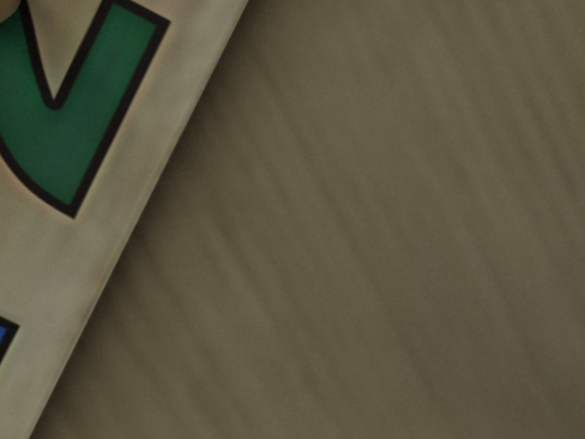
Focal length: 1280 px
How far from the camera would you say the spot at 363,284 is?
=> Measured from the camera, the spot at 363,284 is 17.9 cm away.
How far from the camera would you say the spot at 524,131 is?
=> Measured from the camera, the spot at 524,131 is 16.9 cm away.
How far from the camera would you say the spot at 482,427 is?
=> Measured from the camera, the spot at 482,427 is 18.5 cm away.
How far from the camera would you say the spot at 361,352 is?
=> Measured from the camera, the spot at 361,352 is 18.2 cm away.
How far from the camera would you say the spot at 392,18 is?
=> Measured from the camera, the spot at 392,18 is 16.6 cm away.
